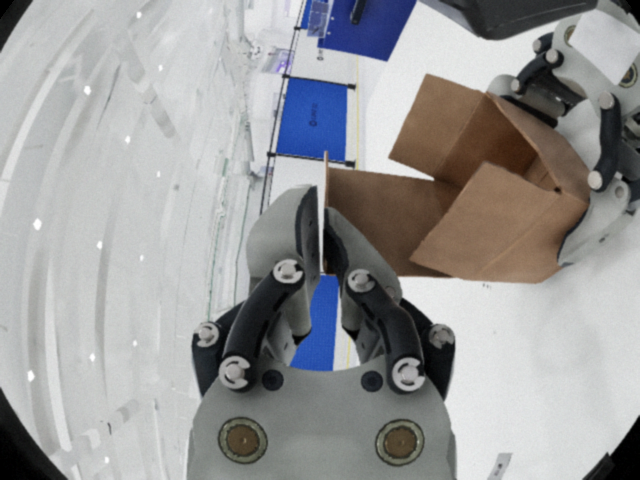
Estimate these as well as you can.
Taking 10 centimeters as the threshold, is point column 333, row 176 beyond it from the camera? yes
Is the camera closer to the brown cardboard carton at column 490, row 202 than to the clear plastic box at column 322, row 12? yes
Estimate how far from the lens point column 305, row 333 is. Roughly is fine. about 11 centimeters
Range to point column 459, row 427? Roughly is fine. about 19 centimeters
